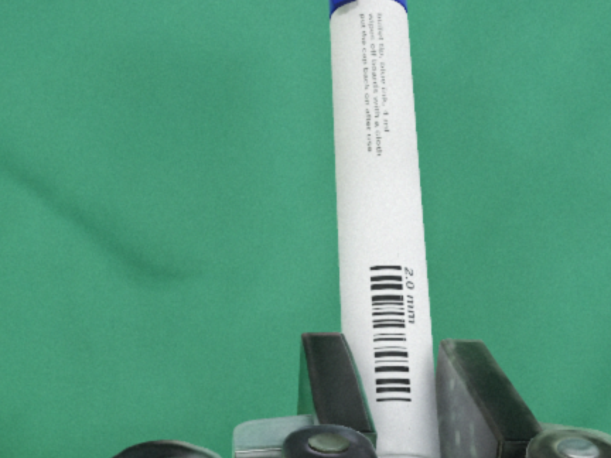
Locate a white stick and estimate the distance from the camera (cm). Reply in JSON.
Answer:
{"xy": [395, 386], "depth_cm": 16.4}

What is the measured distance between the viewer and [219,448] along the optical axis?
240 mm

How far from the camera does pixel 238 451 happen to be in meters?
0.131

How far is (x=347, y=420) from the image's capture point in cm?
13.7

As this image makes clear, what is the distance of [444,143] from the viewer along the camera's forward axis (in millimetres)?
282

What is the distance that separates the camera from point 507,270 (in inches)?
10.57

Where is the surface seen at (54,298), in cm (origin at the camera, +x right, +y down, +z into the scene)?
(-6.2, 1.7, 24.7)

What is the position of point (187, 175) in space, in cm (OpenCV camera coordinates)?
(-3.1, -1.4, 26.9)

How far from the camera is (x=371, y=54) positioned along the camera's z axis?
0.627 feet

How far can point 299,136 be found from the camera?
27.8 cm

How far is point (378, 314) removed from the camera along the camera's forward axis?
16.9 cm

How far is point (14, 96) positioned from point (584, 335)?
0.529 feet
